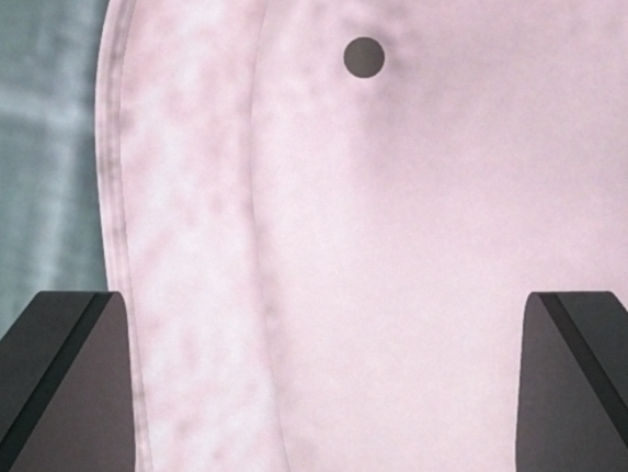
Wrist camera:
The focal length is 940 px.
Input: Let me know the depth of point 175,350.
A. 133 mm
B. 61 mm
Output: A. 133 mm
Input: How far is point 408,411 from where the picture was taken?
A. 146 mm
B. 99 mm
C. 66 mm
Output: A. 146 mm
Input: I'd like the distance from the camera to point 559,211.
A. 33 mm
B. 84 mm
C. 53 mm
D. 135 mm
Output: D. 135 mm
